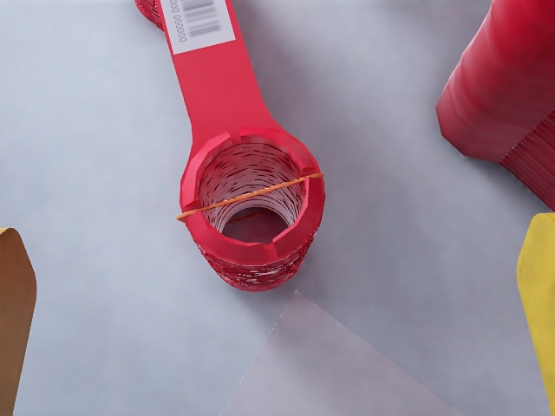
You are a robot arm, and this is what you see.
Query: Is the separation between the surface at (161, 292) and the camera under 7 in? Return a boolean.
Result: false
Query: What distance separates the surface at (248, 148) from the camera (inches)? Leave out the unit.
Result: 6.8
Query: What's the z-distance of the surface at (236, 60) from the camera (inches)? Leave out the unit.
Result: 6.7
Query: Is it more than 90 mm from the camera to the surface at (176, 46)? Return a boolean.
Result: true
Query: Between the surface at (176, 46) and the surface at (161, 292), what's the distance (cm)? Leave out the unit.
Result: 10.4
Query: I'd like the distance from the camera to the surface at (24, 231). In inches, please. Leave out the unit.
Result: 9.6
